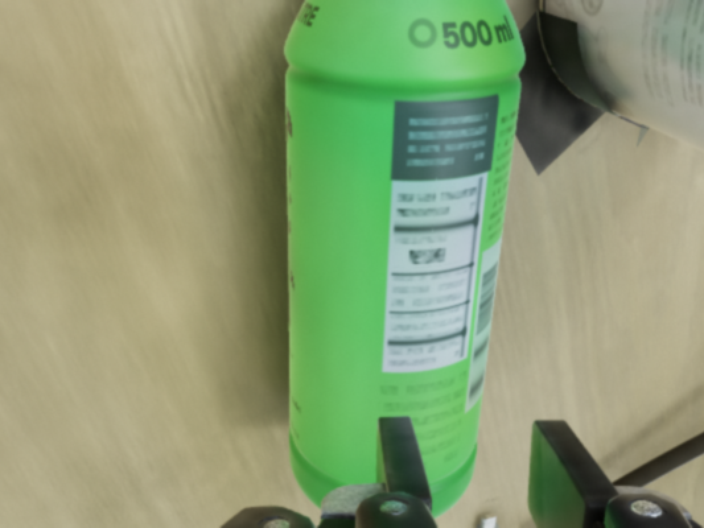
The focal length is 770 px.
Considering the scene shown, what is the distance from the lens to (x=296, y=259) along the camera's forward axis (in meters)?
0.225

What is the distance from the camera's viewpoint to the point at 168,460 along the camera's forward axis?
0.958ft

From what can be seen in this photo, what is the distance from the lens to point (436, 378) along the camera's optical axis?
0.738ft

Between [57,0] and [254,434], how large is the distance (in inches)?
6.70

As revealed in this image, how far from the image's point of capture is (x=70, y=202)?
23.7cm

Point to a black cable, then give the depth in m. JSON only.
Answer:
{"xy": [666, 466], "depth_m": 0.352}

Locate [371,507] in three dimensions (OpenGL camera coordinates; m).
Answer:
(0.003, -0.039, -0.121)

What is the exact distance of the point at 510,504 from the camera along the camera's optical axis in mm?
363

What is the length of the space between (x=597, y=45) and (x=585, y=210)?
3.31 inches

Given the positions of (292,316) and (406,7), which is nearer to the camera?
(406,7)

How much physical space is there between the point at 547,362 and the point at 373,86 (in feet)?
0.604

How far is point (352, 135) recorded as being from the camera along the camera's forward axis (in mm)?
193

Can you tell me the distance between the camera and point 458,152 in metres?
0.194

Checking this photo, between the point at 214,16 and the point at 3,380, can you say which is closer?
the point at 214,16

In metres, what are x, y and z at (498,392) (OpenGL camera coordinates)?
(0.063, -0.055, -0.328)

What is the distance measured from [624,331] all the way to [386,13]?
20.8cm

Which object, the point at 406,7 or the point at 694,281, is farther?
the point at 694,281

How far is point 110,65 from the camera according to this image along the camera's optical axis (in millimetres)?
223
